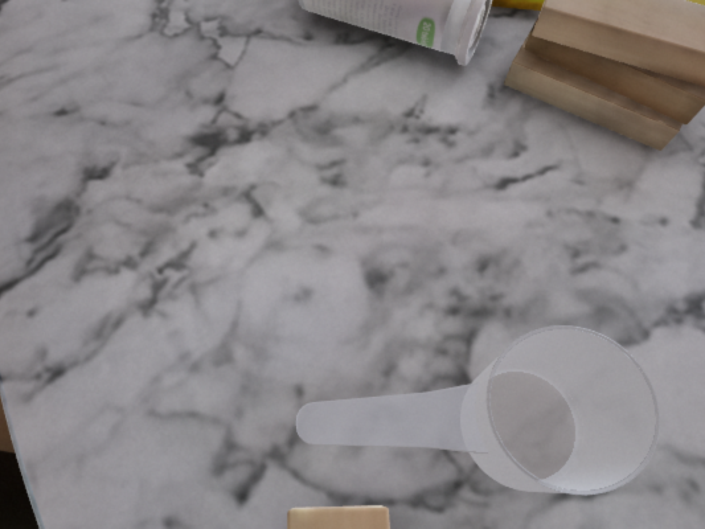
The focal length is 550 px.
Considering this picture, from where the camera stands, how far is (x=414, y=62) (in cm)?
26.4

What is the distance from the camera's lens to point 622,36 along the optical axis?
21.6cm

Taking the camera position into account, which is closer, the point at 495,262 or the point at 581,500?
the point at 581,500

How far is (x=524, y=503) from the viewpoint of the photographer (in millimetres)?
190

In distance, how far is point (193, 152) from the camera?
0.796ft

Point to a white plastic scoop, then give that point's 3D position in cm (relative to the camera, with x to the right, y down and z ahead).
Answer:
(618,422), at (8.4, 5.0, 17.6)

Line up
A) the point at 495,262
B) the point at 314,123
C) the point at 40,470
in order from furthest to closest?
the point at 314,123 > the point at 495,262 > the point at 40,470

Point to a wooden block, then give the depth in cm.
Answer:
(558,93), 24.7 cm

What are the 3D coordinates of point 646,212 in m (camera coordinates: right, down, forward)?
(0.123, -0.022, 0.235)

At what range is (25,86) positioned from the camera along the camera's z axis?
25.5 centimetres

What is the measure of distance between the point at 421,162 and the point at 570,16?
3.13 inches

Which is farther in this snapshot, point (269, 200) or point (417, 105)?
point (417, 105)

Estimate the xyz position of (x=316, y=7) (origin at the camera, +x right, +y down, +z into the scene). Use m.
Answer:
(-0.017, -0.122, 0.260)

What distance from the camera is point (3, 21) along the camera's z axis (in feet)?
0.89

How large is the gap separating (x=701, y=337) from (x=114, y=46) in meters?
0.29

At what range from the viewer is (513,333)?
213 millimetres

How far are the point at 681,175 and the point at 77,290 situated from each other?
25.9cm

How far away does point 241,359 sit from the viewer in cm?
20.7

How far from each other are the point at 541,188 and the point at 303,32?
0.452ft
